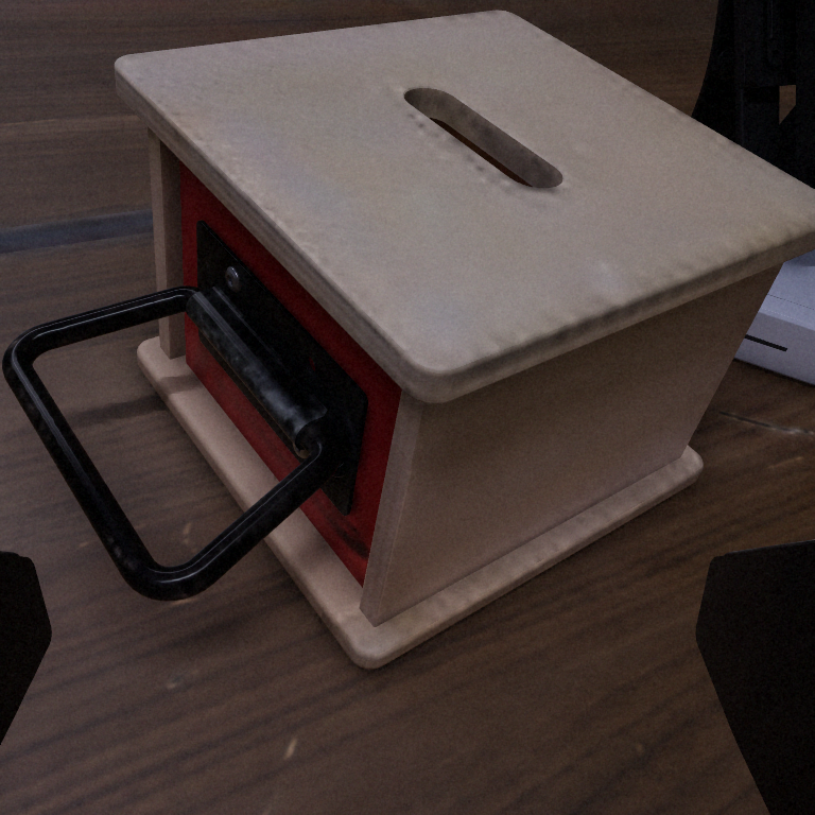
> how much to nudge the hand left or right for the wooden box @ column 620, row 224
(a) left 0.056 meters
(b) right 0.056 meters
(b) right 0.056 meters
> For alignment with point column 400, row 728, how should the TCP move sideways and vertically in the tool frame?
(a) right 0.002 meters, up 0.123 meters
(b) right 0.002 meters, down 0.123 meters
(b) right 0.002 meters, down 0.123 meters
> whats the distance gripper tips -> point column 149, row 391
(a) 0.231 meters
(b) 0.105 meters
(a) 0.231 meters
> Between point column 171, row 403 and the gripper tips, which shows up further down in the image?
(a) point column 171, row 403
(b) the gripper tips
(b) the gripper tips
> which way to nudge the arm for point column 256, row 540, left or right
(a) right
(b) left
(b) left
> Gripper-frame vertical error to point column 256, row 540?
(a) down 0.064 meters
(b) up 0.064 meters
(a) down 0.064 meters
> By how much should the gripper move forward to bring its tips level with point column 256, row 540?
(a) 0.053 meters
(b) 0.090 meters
(b) 0.090 meters
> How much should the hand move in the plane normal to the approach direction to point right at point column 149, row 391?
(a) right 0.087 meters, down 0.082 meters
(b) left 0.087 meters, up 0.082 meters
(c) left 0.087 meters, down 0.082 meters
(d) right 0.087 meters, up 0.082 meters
(c) left 0.087 meters, down 0.082 meters
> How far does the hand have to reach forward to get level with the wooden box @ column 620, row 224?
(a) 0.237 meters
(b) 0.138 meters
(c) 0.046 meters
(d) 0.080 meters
(b) 0.138 meters
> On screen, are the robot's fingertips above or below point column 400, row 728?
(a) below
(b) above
(b) above
